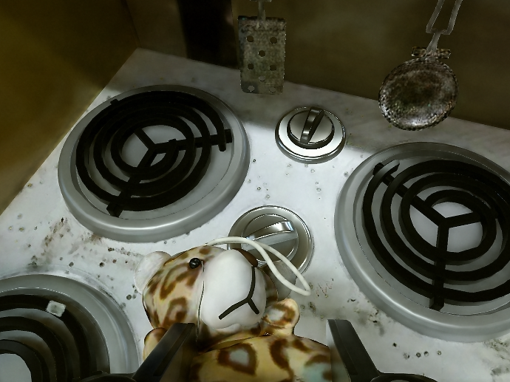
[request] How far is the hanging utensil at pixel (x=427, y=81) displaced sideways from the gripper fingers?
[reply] 91 mm to the right
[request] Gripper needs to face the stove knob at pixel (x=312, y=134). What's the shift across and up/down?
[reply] 29 mm to the right, 86 mm up
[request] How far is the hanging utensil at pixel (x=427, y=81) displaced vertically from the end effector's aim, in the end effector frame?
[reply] 108 mm up
